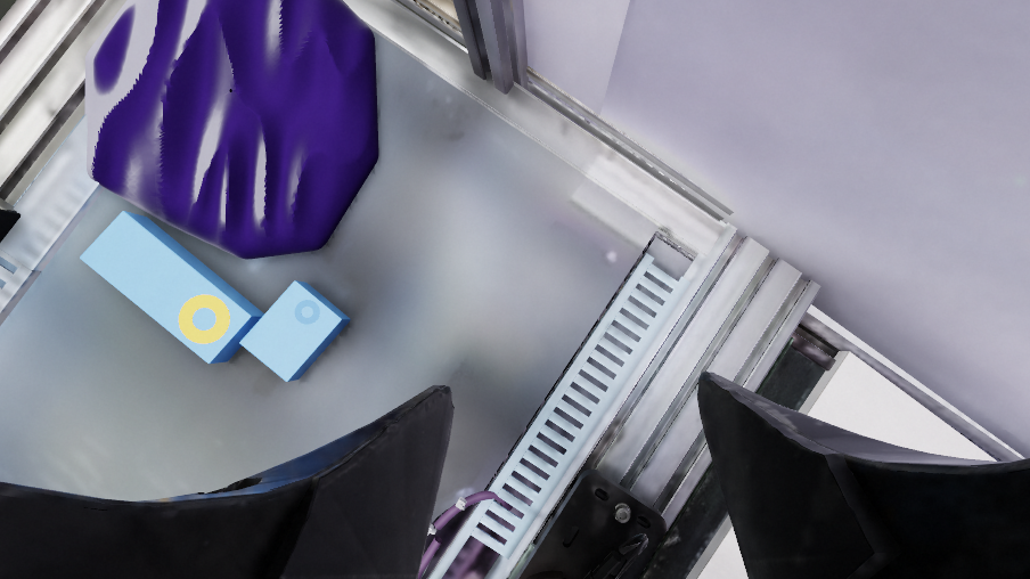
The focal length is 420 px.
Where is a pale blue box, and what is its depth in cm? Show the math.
Position in the image: (304, 323)
Edges: (266, 364), (324, 297)
Size in the image = √((324 − 266)² + (364 − 297)²) = 89 px
True size ≈ 5.8 cm
Depth = focal length × true size ÷ size in the image = 420 × 5.8 ÷ 89 = 27.4 cm
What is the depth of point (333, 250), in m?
0.304
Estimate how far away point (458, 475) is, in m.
0.303
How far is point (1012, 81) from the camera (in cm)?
13.8
